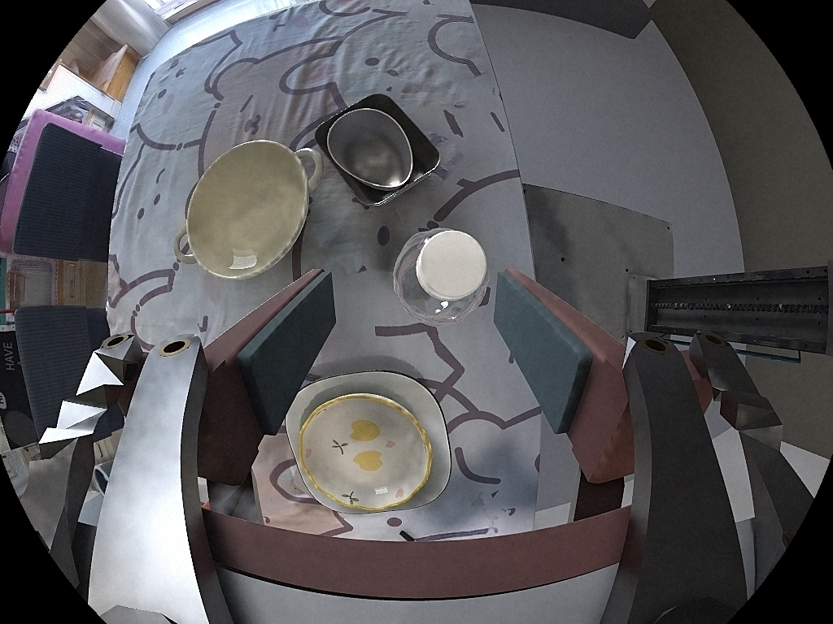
Q1. side-to-side offset of the grey oval bowl at x=356, y=136 from fingertips
Reply in plain English.
A1. The left-right offset of the grey oval bowl at x=356, y=136 with respect to the end effector is 7 centimeters left.

Q2. What's the approach distance from the fingertips to the cream bowl at x=231, y=207? Reply in plain English.
A2. The forward distance from the fingertips along the gripper's axis to the cream bowl at x=231, y=207 is 26 centimeters.

Q3. What lateral correction lines the TCP up with the white bowl at x=343, y=453? Reply in plain English.
A3. The left/right displacement of the white bowl at x=343, y=453 relative to the tool tip is 9 centimeters left.

Q4. On which side, left or right, of the fingers is the cream bowl at x=231, y=207? Reply in plain English.
A4. From the hand's current position, the cream bowl at x=231, y=207 is to the left.

Q5. What up/down adjustment of the end effector, in its own frame, centers it on the white bowl at x=343, y=453? Reply in plain English.
A5. From the hand camera's perspective, the white bowl at x=343, y=453 is offset from the gripper centerline by 25 centimeters down.

Q6. Estimate the left/right move needed to align the gripper with point x=201, y=242. Reply in plain English.
A6. Measured left/right from the fingertips, point x=201, y=242 sits 27 centimeters left.

Q7. Check the distance from my fingertips to point x=413, y=136. Reply in plain English.
A7. Measured at the fingertips, my distance to point x=413, y=136 is 29 centimeters.

